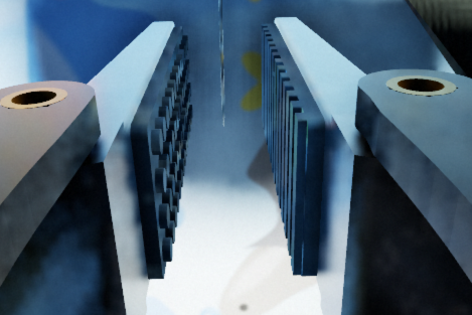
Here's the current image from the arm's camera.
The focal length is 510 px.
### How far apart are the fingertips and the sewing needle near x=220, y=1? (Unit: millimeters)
17 mm

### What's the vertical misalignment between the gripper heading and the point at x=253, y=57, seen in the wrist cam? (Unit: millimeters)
up by 2 mm

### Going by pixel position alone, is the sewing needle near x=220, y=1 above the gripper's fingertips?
yes

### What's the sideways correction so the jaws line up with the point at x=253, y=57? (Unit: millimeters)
right by 6 mm

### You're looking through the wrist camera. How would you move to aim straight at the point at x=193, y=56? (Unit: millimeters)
left by 8 mm; up by 2 mm

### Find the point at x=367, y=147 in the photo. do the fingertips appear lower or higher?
higher

